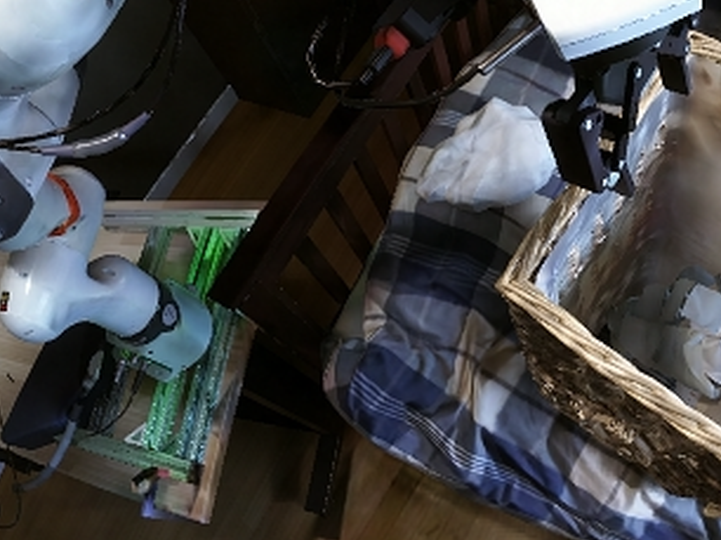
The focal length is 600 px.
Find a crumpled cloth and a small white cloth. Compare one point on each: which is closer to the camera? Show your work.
Crumpled cloth: pixel (656, 324), depth ≈ 78.9 cm
Small white cloth: pixel (467, 168), depth ≈ 104.2 cm
Compare the depths: 78.9 < 104.2
Answer: crumpled cloth
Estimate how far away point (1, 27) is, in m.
0.283
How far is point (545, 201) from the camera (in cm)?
106.7
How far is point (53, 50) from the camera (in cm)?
31.3
